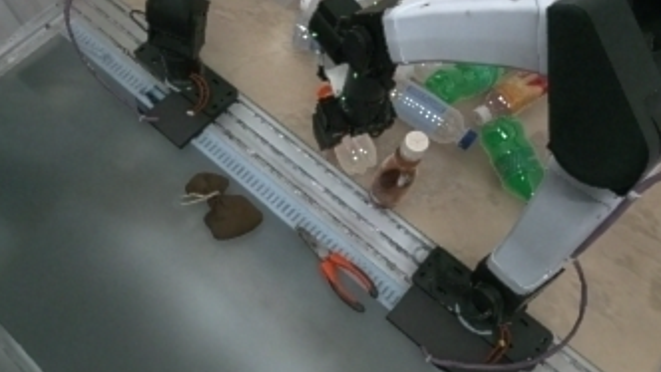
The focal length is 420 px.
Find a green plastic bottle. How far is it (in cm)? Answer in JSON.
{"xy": [516, 168], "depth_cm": 63.6}
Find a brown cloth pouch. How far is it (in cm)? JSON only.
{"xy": [243, 217], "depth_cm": 64.9}
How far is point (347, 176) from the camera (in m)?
0.693
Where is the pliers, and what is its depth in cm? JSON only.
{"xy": [319, 245], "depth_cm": 64.0}
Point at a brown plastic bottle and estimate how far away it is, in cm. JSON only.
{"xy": [383, 195], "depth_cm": 62.7}
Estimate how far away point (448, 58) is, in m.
0.372
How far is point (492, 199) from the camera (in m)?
0.678
